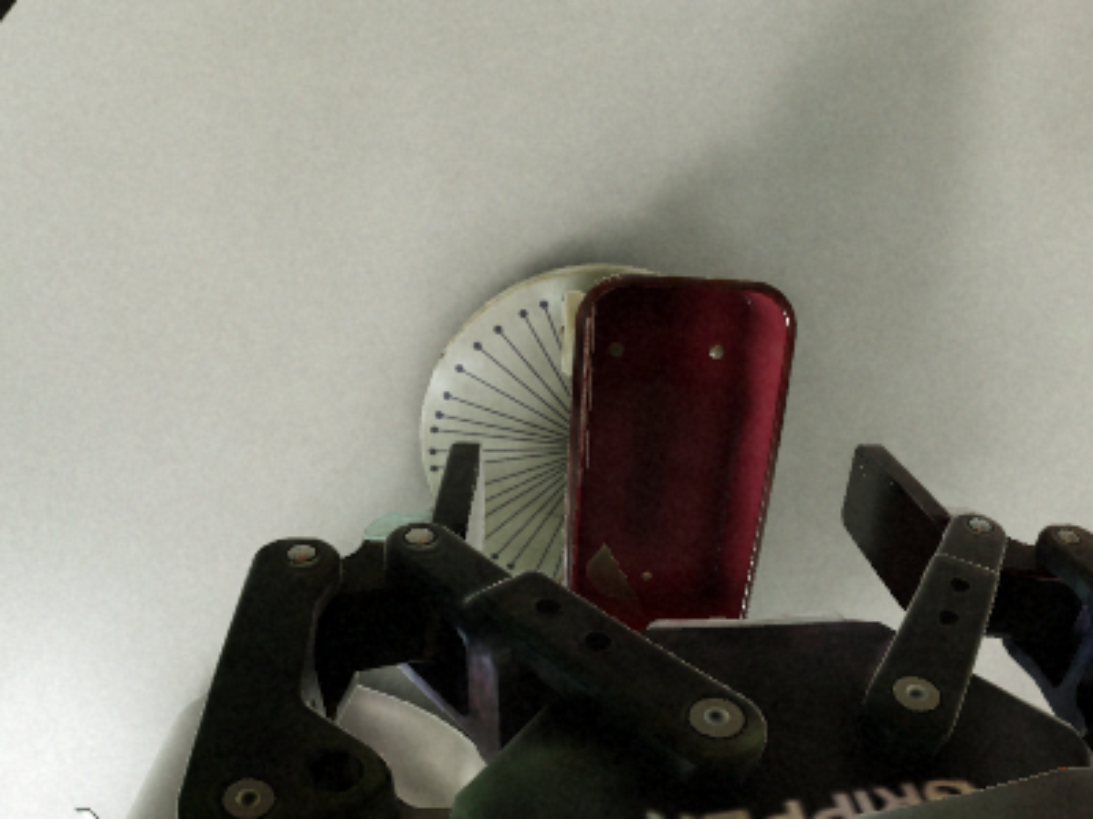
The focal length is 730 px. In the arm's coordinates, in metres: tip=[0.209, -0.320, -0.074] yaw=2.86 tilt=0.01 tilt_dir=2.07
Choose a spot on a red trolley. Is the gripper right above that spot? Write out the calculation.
Red trolley: at (639, 425)
Where the gripper would land: (659, 443)
Error right in the picture ≈ -0.006 m
Error up in the picture ≈ 0.005 m
Picture right, in the arm's axes = (cos(yaw), sin(yaw)) = (cos(2.86), sin(2.86)) = (-0.961, 0.278)
Picture up, in the arm's axes = (-sin(yaw), cos(yaw)) = (-0.278, -0.961)
Move = error right × picture right + error up × picture up = -0.006 × (-0.961, 0.278) + 0.005 × (-0.278, -0.961) = (0.004, -0.006) m
New position = tip + move = (0.209, -0.320) + (0.004, -0.006) = (0.213, -0.326) m
Length of the move = √(0.004² + (-0.006)²) = 0.007 m
Lined up (within 0.02 m)? 0.007 < 0.02, so yes
